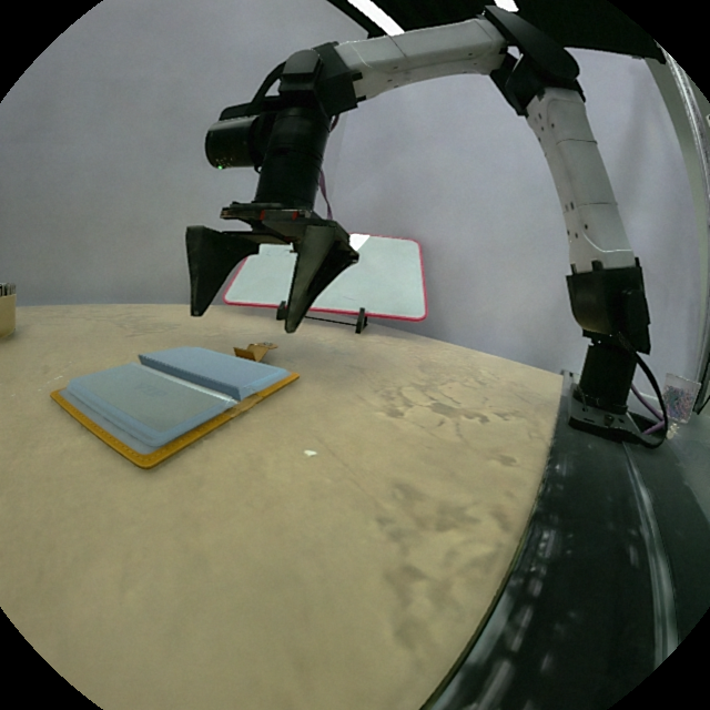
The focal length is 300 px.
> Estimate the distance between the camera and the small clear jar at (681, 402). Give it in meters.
0.218 meters
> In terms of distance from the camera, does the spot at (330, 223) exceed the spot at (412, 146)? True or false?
False
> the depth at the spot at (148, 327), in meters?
0.322 meters
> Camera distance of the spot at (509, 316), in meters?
0.584 meters
